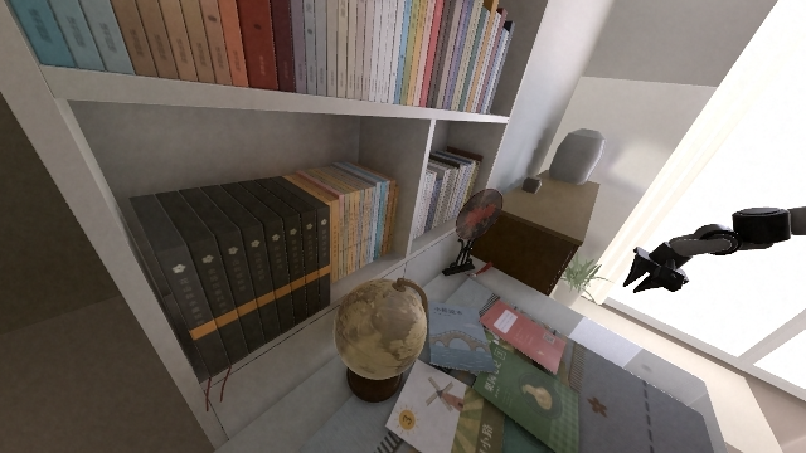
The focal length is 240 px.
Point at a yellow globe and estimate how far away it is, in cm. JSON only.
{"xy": [372, 340], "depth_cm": 41.4}
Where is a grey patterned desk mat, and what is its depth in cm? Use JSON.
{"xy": [607, 412], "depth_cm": 58.1}
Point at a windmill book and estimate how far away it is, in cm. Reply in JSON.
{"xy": [431, 422], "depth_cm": 50.5}
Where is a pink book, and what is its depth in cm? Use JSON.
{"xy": [538, 337], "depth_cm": 73.5}
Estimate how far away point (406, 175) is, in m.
0.597
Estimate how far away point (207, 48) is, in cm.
22.2
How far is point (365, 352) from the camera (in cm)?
41.4
